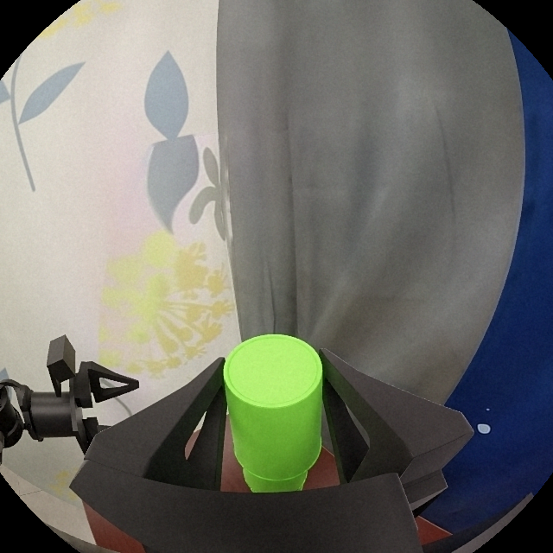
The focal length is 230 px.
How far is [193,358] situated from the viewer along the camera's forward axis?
1.264 feet

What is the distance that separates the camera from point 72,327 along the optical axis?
0.220m

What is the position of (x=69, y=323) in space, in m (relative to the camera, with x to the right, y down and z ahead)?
(-0.270, 0.061, 0.216)

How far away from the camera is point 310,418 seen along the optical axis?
87 mm

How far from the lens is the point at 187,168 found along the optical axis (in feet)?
0.920

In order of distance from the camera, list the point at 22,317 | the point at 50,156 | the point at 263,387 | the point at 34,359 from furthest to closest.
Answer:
1. the point at 34,359
2. the point at 22,317
3. the point at 50,156
4. the point at 263,387

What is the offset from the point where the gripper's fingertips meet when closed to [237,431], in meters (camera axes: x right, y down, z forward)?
(-0.017, 0.031, -0.015)

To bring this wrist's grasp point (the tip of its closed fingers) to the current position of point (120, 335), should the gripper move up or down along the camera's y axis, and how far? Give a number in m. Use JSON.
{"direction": "down", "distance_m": 0.041}

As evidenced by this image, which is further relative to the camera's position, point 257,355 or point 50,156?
point 50,156

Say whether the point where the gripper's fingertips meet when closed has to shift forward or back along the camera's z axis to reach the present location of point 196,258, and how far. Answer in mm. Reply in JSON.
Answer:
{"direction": "forward", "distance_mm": 229}

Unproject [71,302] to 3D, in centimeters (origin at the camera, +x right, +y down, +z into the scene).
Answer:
(-25.7, 3.3, 21.2)

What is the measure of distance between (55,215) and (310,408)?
0.985ft

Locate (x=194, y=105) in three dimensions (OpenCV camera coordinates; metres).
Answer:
(-0.114, -0.239, 0.252)

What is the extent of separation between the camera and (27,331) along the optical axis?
0.572 ft

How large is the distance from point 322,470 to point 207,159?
2.056ft

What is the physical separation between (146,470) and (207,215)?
340 mm

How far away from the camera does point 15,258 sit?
0.146 metres

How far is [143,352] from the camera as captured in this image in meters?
0.308

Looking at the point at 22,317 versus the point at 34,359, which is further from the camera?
the point at 34,359

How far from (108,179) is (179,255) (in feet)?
0.478

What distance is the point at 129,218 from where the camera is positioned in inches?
9.42

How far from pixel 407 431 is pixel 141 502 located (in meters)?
0.056

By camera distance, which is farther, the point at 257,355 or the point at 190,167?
the point at 190,167

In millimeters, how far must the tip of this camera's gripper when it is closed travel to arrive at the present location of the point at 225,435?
503

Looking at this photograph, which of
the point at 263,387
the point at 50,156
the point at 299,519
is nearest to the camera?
the point at 299,519

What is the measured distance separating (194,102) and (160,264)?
236 millimetres

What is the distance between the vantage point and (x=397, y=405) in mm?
48
